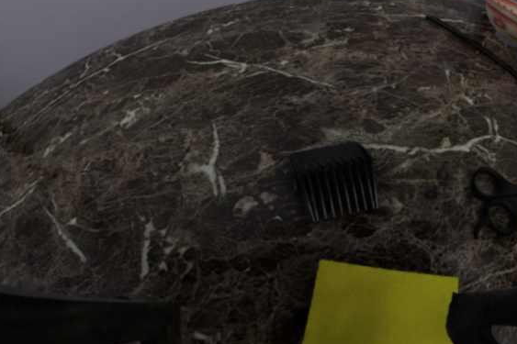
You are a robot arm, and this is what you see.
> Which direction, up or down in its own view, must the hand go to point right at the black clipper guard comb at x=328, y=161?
Up
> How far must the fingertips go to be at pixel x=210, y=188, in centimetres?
12.9 centimeters
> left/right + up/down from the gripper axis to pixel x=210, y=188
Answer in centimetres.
6.2 centimeters left, 4.1 centimeters up
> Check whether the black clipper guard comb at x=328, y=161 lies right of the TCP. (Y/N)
Y
